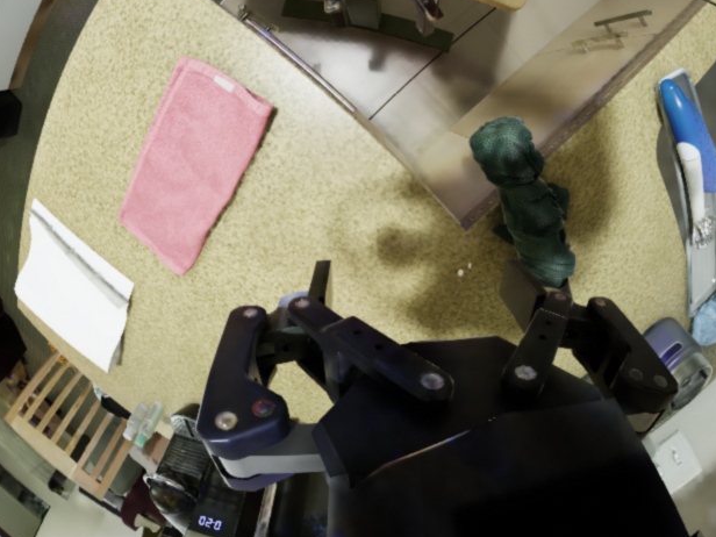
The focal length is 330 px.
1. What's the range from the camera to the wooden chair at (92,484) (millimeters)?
705
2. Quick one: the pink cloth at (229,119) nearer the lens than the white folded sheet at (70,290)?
yes
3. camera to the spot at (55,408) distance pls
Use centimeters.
73.9
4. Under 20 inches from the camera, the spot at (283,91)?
yes
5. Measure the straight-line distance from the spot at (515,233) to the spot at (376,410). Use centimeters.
32.3
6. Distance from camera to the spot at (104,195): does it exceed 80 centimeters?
no
